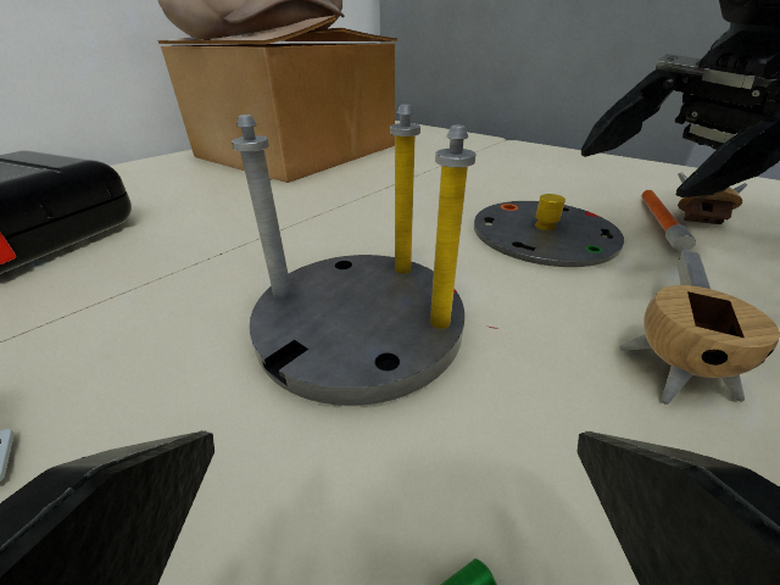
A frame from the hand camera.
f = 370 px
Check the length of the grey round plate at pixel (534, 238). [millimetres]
Maybe 135 mm.
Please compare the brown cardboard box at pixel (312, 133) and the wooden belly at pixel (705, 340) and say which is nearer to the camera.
Pretty sure it's the wooden belly.
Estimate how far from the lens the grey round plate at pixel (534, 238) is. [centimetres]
Estimated at 33.1 cm.
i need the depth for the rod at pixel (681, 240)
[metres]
The rod at pixel (681, 240) sits about 0.314 m away.
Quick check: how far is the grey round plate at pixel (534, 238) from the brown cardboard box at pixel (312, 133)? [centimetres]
They're about 32.1 cm apart.
